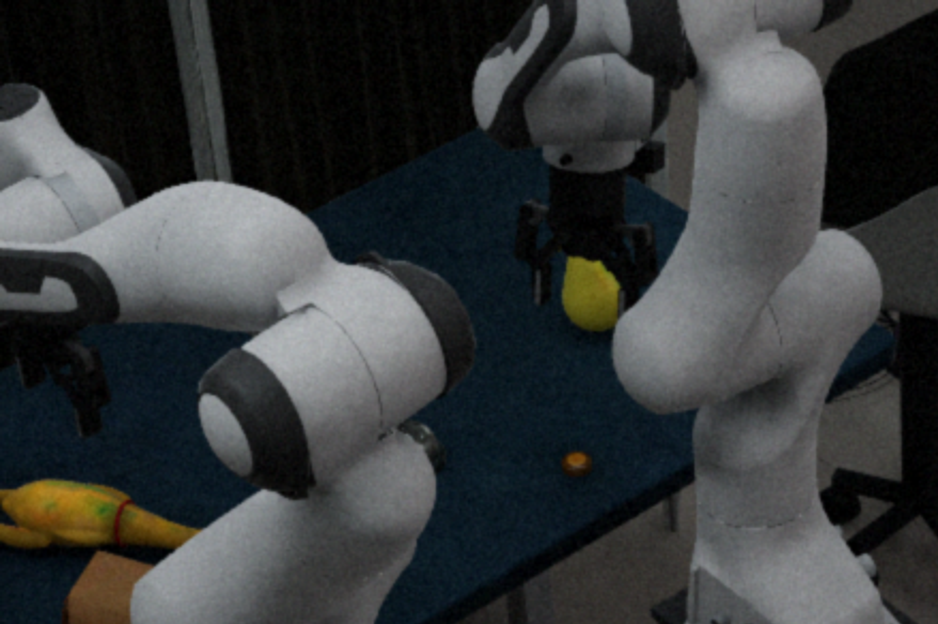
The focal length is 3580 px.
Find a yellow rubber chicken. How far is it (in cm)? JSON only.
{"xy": [60, 509], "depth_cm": 346.1}
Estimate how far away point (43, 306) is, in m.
2.789
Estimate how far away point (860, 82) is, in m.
5.171
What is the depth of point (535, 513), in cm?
348.5
